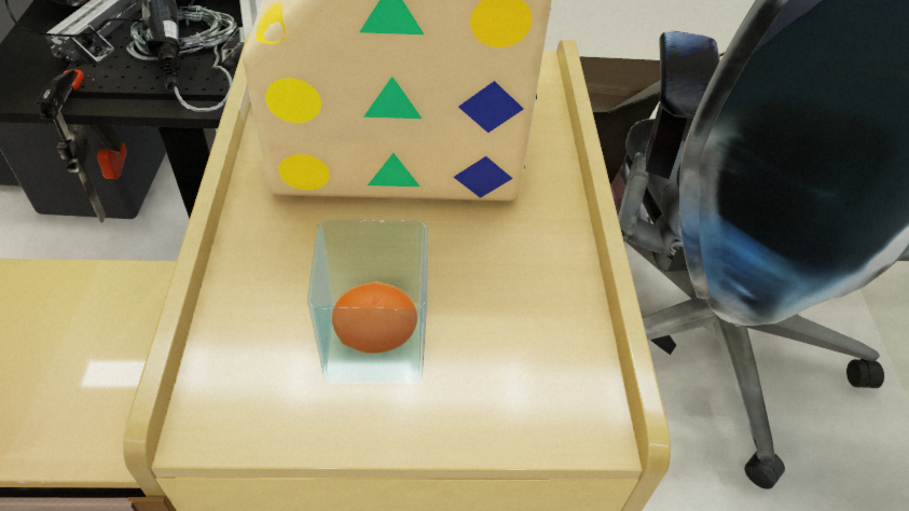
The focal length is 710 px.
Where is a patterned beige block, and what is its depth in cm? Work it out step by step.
Pixel: (399, 39)
Endpoints: (250, 34), (544, 41)
Apparent size = √((544 − 250)² + (41 − 34)²) = 294 px
Physical size ≈ 17.0 cm
Distance from the camera = focal length × physical size / apparent size = 710 × 17.0 / 294 = 41.1 cm
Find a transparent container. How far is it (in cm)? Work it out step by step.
Pixel: (347, 253)
Endpoints: (367, 218), (367, 383)
Apparent size = 383 − 218 = 165 px
Physical size ≈ 9.4 cm
Distance from the camera = focal length × physical size / apparent size = 710 × 9.4 / 165 = 40.4 cm
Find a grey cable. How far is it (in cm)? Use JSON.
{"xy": [197, 11], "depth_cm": 115.7}
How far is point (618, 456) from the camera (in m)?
0.381
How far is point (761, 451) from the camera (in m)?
1.357
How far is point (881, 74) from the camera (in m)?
0.812
